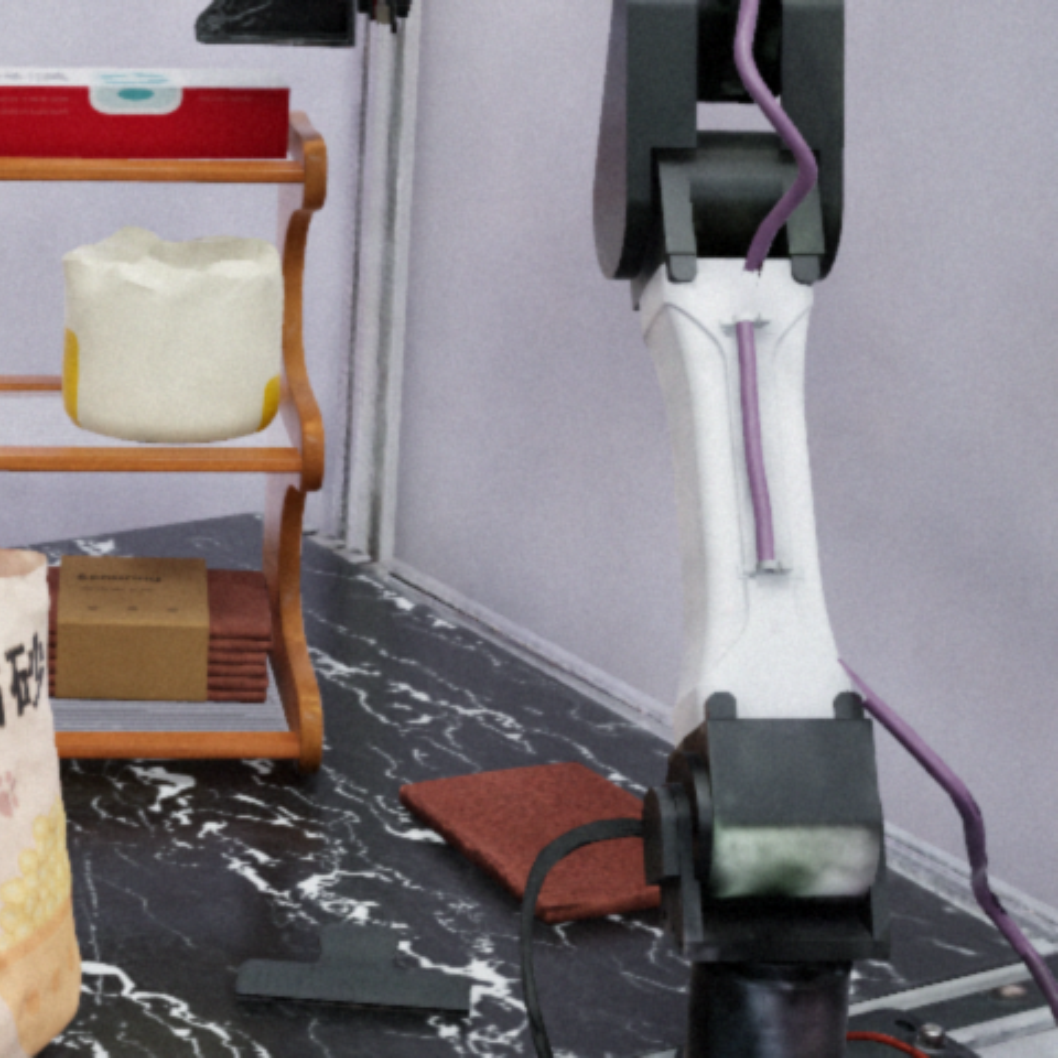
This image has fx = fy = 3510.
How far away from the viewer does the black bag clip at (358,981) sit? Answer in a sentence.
The black bag clip at (358,981) sits about 5.0 feet away.

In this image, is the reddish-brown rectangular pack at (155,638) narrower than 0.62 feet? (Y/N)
Y

